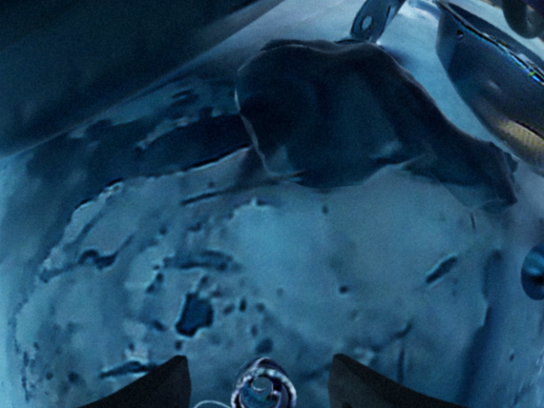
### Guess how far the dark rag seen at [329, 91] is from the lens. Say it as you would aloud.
One hundred twenty-two millimetres.

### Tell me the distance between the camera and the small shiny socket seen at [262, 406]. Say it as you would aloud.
Sixty-four millimetres.

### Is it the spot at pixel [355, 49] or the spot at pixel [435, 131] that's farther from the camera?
The spot at pixel [355, 49].

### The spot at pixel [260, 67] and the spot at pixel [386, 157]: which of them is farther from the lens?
The spot at pixel [260, 67].

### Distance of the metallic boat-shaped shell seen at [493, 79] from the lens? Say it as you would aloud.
One hundred twenty-six millimetres.

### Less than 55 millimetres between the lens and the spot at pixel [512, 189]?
No.

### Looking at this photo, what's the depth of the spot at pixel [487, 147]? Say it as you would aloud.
One hundred twenty millimetres.

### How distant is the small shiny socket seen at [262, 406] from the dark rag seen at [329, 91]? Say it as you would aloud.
One hundred thirty-four millimetres.

